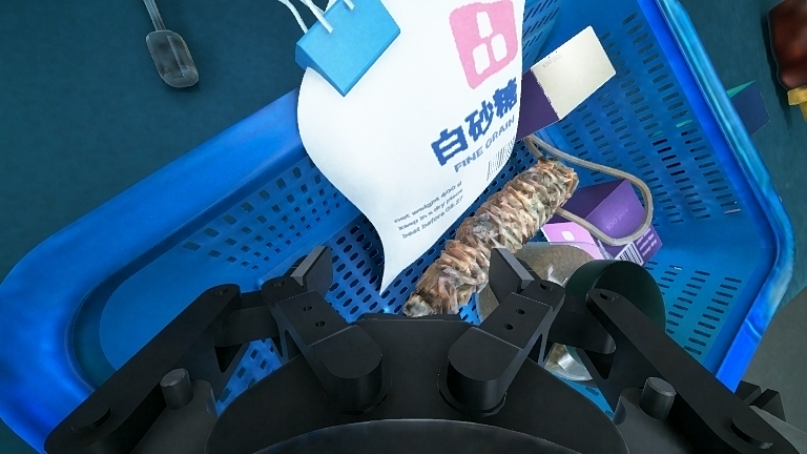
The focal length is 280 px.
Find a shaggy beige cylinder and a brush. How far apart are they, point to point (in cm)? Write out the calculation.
Shaggy beige cylinder: pixel (490, 227), depth ≈ 19.2 cm
Brush: pixel (174, 47), depth ≈ 16.2 cm
Difference across the image ≈ 22.0 cm
Depth difference = 19.2 − 16.2 = 3.0 cm
Total distance = √(difference across the image² + depth difference²) = √(22.0² + 3.0²) = 22.2 cm
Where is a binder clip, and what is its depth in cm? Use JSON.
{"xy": [350, 47], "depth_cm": 8.7}
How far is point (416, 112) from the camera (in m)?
0.106
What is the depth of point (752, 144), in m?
0.192
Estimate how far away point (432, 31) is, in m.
0.102
